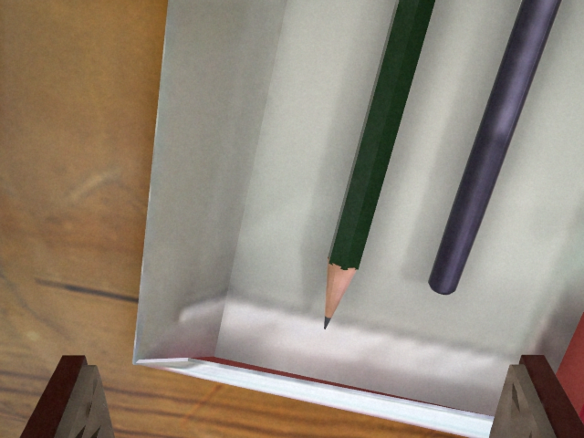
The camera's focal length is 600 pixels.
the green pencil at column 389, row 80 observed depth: 4.7 inches.
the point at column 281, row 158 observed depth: 5.2 inches.
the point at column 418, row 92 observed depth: 5.0 inches.
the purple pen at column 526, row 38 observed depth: 4.5 inches.
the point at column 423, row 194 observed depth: 5.3 inches.
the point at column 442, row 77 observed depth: 5.0 inches.
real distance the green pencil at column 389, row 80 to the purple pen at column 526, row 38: 1.1 inches.
